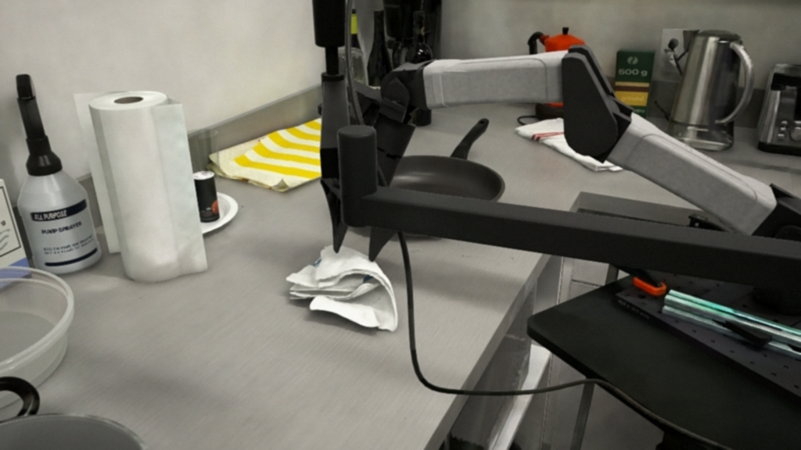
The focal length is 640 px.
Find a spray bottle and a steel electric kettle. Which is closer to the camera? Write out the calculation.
Spray bottle: pixel (59, 223), depth ≈ 100.9 cm
Steel electric kettle: pixel (704, 110), depth ≈ 153.2 cm
Comparison: 100.9 < 153.2
Answer: spray bottle
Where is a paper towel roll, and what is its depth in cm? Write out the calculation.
Position in the image: (145, 165)
Edge pixels: (126, 91), (158, 281)
Size in pixels = √((158 − 126)² + (281 − 91)²) = 193 px
Physical size ≈ 29.7 cm
Distance = focal length × physical size ÷ size in pixels = 640 × 29.7 ÷ 193 = 98.5 cm
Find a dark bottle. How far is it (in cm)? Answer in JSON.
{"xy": [416, 51], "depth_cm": 168.2}
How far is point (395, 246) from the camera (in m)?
1.126
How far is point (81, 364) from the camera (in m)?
0.834
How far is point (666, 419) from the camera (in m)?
0.680
